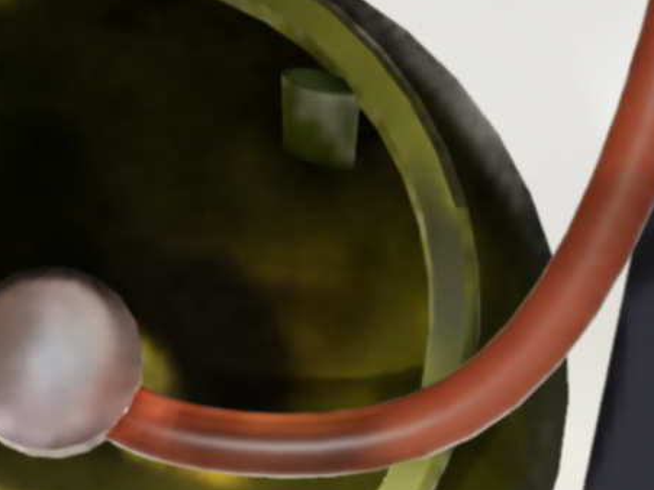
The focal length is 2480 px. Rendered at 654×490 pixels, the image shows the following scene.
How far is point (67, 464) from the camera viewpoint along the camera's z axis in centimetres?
58.2

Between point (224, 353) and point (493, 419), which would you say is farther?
point (224, 353)

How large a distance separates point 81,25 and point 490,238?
4.62 inches

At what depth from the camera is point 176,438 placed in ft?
1.742

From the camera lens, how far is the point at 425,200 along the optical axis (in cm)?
53.6

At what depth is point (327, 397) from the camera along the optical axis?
59.4cm

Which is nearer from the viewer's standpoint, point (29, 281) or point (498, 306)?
point (29, 281)

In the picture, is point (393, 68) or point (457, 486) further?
point (457, 486)

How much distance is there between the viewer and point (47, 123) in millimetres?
600

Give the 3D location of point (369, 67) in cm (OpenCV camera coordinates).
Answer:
(0.9, -3.9, 54.1)

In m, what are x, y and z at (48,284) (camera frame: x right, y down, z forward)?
(-0.060, 0.009, 0.530)

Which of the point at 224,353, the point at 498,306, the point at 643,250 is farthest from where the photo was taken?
the point at 643,250

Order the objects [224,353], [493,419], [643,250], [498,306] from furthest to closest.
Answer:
[643,250] → [498,306] → [224,353] → [493,419]

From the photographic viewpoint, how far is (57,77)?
1.987 feet

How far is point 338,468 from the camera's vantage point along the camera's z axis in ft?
1.734

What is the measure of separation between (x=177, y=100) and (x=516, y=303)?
0.103 meters

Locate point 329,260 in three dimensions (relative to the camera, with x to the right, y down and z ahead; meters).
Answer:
(0.001, 0.004, 0.600)

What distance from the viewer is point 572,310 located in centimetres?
50.7

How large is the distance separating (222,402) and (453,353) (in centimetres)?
7.7

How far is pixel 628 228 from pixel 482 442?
134 mm

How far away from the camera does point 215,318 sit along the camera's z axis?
0.587 meters

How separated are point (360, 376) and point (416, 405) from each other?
7.6 cm
